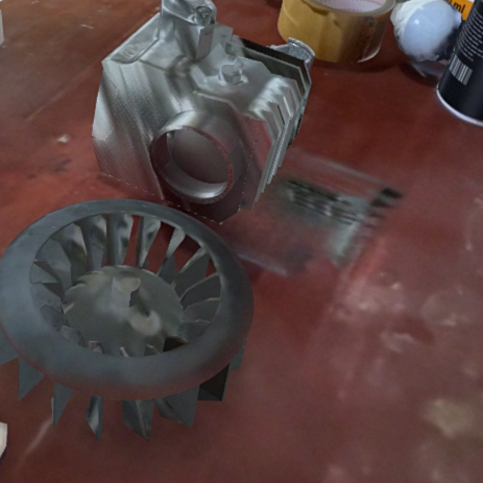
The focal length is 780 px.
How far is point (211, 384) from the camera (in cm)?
40.8
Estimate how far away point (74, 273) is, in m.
0.445
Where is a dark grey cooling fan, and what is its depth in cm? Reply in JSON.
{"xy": [187, 336], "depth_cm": 41.4}
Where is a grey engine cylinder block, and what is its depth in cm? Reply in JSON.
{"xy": [243, 96], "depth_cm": 46.1}
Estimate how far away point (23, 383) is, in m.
0.393
